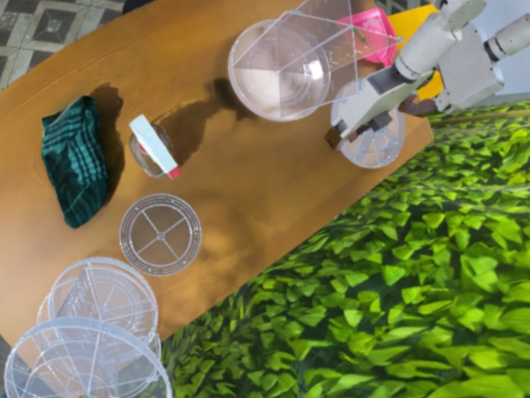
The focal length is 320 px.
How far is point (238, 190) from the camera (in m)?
0.666
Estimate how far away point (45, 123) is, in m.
0.497
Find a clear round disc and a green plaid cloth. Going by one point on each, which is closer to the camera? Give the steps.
Clear round disc: at (167, 243), depth ≈ 62.5 cm
Green plaid cloth: at (86, 189), depth ≈ 51.6 cm
Comparison: 51.6 < 62.5
Answer: green plaid cloth
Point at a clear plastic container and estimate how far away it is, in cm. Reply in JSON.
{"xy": [280, 81], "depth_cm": 64.4}
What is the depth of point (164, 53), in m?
0.562
